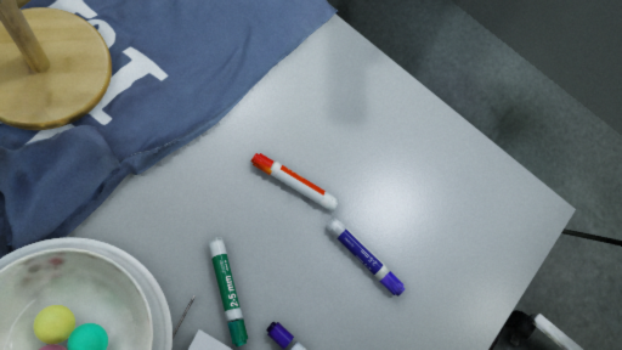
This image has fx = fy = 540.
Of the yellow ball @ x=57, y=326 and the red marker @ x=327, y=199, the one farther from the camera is the red marker.
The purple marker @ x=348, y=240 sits 65.3 cm from the camera.
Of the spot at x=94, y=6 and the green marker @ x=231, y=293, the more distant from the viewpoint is the spot at x=94, y=6.
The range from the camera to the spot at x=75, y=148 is 61.7 cm.
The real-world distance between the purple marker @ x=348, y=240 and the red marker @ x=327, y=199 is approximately 5.5 cm.
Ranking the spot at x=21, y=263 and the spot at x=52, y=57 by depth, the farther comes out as the spot at x=52, y=57.
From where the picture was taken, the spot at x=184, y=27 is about 72.0 cm away.
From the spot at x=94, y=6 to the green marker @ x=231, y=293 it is 41.7 cm.
